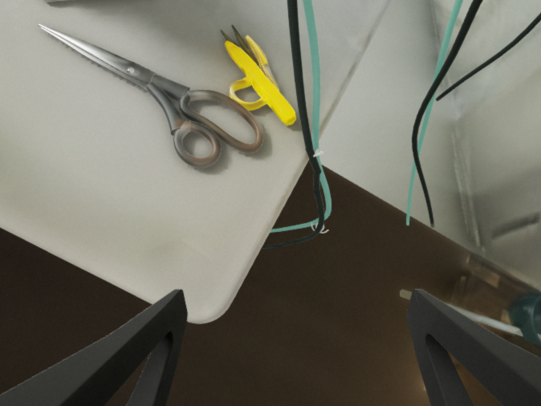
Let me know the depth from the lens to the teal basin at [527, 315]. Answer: Around 42.2 inches.
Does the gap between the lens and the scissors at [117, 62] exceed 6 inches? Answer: Yes.
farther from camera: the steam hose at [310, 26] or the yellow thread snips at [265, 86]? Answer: The yellow thread snips.
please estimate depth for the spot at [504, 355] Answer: Around 2.5 inches.
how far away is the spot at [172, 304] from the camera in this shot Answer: Around 4.0 inches.
